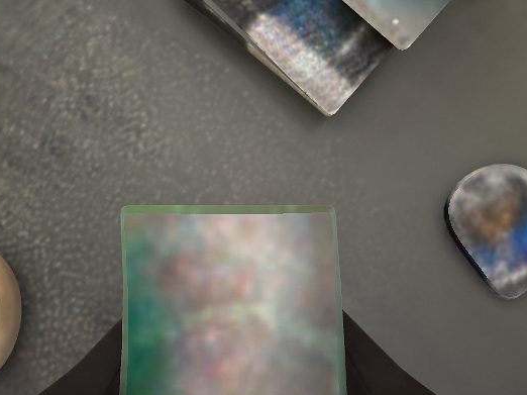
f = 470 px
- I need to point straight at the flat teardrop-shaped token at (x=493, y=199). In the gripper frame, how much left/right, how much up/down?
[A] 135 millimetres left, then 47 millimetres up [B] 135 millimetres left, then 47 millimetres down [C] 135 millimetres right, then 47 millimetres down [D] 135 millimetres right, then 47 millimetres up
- [C] 135 millimetres right, then 47 millimetres down
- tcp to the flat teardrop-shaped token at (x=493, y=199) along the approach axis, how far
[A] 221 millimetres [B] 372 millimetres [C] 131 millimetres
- [C] 131 millimetres
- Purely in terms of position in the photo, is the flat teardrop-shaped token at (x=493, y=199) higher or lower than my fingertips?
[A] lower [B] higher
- [B] higher
